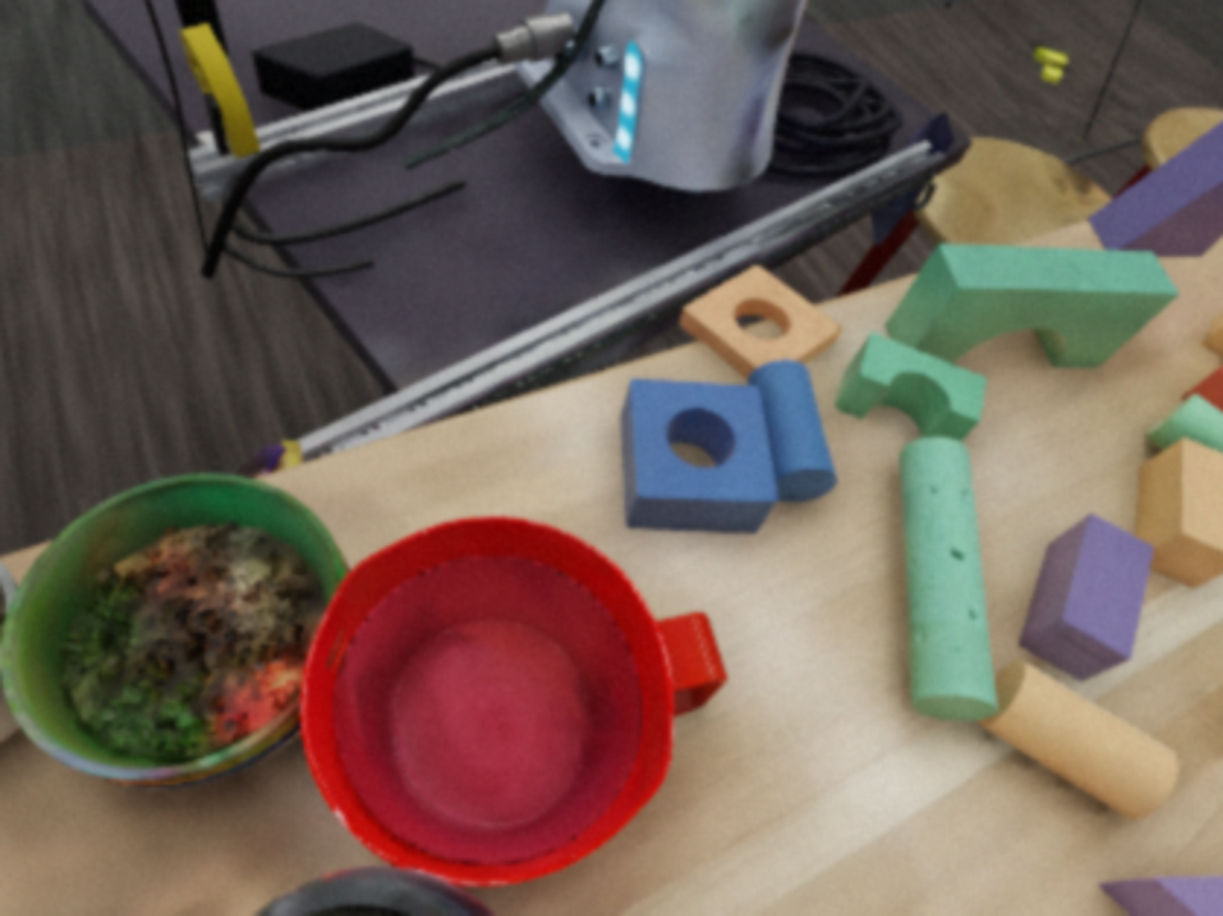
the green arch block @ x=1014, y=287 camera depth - 47 cm
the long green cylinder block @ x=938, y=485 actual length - 15 cm
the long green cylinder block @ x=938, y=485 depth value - 43 cm
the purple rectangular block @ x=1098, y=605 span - 8 cm
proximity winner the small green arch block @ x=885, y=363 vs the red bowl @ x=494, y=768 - The red bowl
